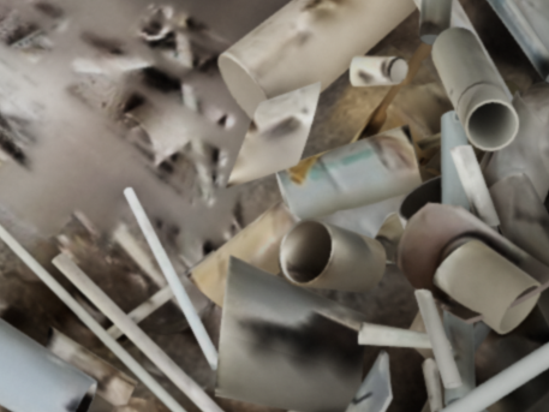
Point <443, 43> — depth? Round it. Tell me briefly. Looking through the camera, point <443, 43> is about 2.9m away.
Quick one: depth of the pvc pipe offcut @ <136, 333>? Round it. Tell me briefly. Relative to the camera, the pvc pipe offcut @ <136, 333> sits at a depth of 3.0m.
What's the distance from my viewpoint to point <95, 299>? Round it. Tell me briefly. Point <95, 299> has a depth from the camera of 3.0m.
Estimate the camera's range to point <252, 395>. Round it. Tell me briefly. In camera coordinates, point <252, 395> has a depth of 2.9m.
